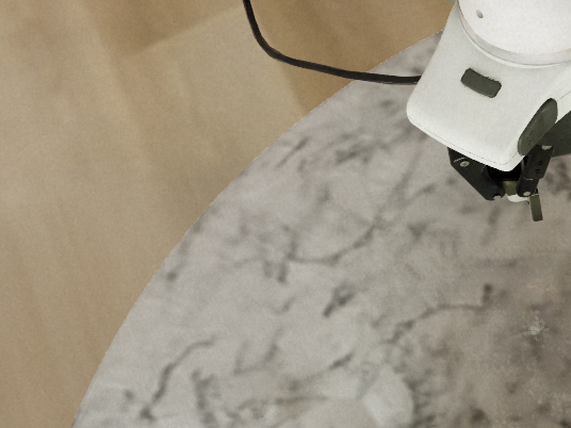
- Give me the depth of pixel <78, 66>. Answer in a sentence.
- Its depth is about 2.03 meters.
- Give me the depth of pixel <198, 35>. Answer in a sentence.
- Its depth is about 2.01 meters.
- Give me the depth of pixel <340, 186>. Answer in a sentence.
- Its depth is about 1.01 meters.
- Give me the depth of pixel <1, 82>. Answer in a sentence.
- Its depth is about 2.05 meters.
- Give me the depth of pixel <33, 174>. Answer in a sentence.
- Its depth is about 1.97 meters.
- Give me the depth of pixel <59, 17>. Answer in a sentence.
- Its depth is about 2.08 meters.
